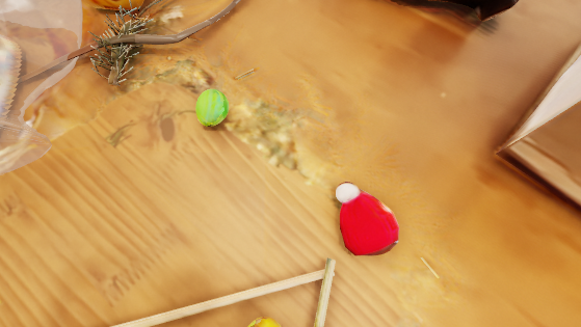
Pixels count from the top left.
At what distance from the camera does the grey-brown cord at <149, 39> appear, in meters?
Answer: 0.207 m
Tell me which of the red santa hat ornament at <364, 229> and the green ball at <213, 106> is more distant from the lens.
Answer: the green ball
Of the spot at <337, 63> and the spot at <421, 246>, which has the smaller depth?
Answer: the spot at <421, 246>
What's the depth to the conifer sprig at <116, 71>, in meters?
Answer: 0.199 m
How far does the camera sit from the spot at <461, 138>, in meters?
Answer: 0.214 m
